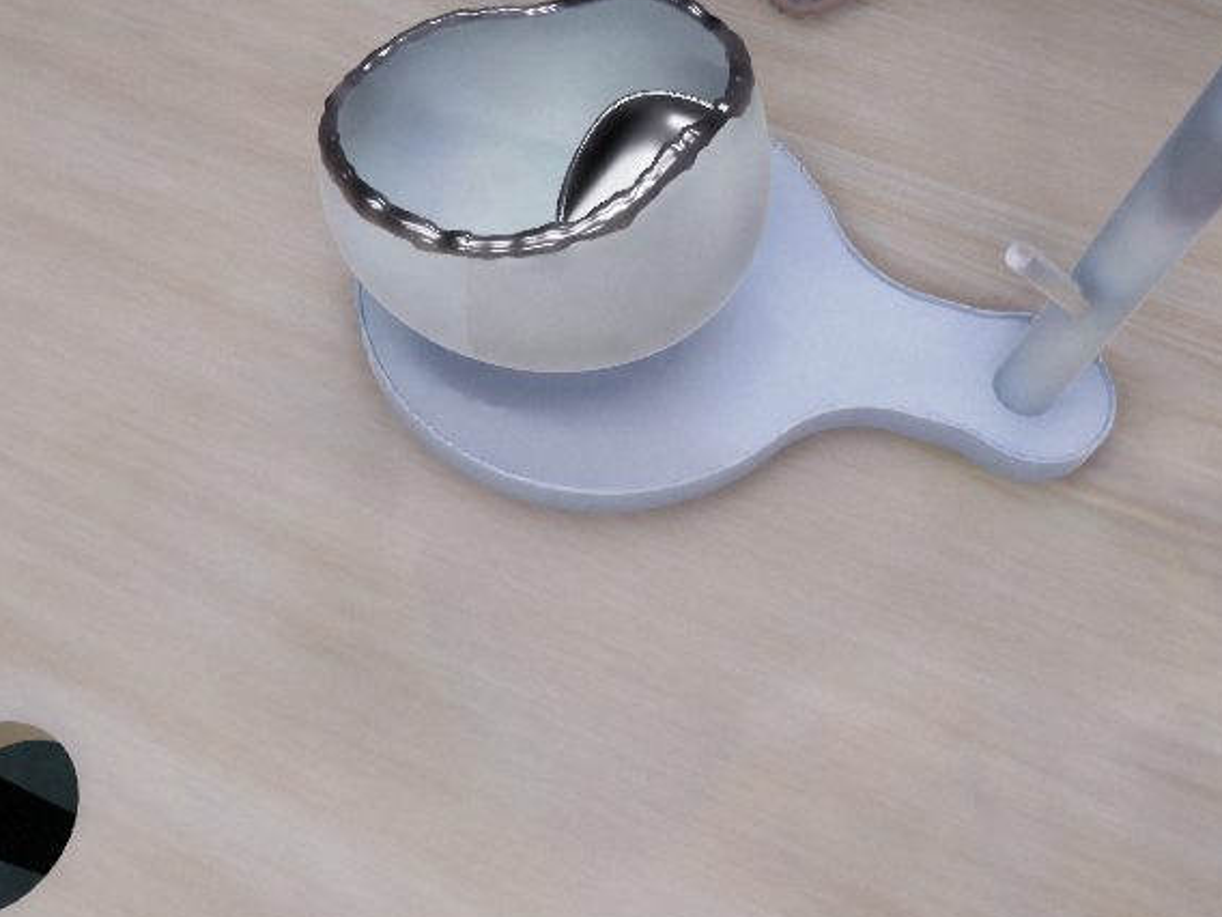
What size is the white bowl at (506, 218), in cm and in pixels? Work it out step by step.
Physical size ~ 12.3 cm
Opposite edges: (327, 218), (770, 153)
Size in pixels = sqrt((770 - 327)**2 + (218 - 153)**2) = 448 px
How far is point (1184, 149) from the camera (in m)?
0.273
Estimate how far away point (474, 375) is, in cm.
37.4
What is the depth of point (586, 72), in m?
0.400
